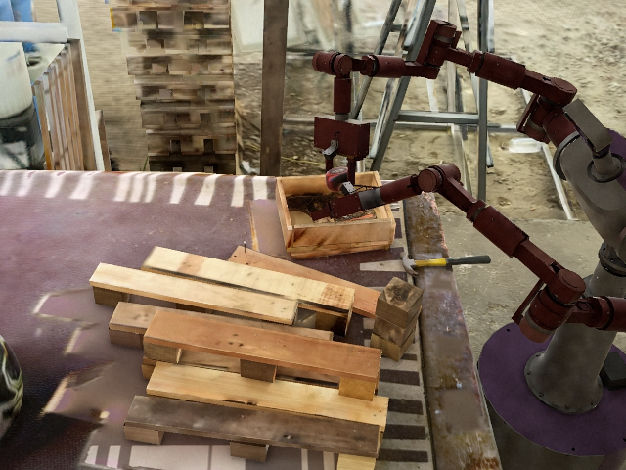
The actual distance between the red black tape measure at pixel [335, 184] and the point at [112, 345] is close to 0.70 m.
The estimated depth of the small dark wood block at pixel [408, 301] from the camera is 1.82 m.
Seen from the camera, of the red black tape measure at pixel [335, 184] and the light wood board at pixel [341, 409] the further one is the red black tape measure.
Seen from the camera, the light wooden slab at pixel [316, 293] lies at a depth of 1.95 m.
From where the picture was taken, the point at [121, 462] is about 1.67 m away.
